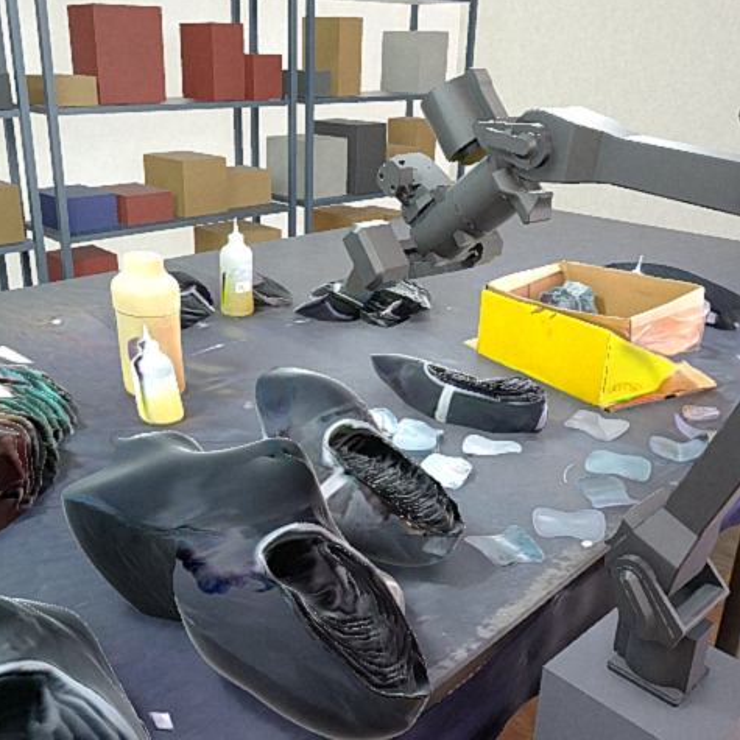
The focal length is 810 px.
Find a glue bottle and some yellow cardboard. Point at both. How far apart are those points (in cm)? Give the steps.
Glue bottle: pixel (231, 292), depth ~ 160.5 cm
Yellow cardboard: pixel (558, 351), depth ~ 124.8 cm
Gap in the image plane ~ 55.5 cm
Depth gap = 160.5 - 124.8 = 35.7 cm
Total distance = sqrt(gap in the image plane**2 + depth gap**2) = sqrt(55.5**2 + 35.7**2) = 66.0 cm
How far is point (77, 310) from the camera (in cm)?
165.7
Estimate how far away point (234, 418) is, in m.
1.185
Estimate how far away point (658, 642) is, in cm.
67.4
